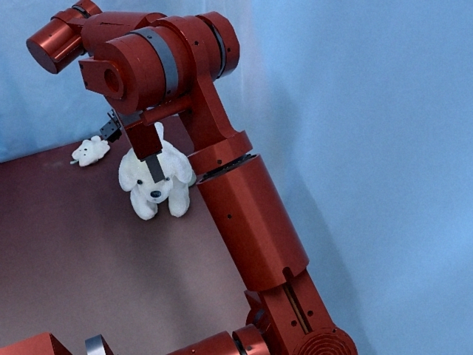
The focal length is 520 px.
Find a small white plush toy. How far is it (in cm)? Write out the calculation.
Position in the image: (83, 154)
Opposite edges: (79, 164), (101, 139)
Size in pixels = √((101 − 79)² + (164 − 139)²) = 33 px
True size ≈ 7.2 cm
Distance = focal length × true size ÷ size in pixels = 520 × 7.2 ÷ 33 = 113.5 cm
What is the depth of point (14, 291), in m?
0.970
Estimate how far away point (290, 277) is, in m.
0.490
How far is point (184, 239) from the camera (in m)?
1.050
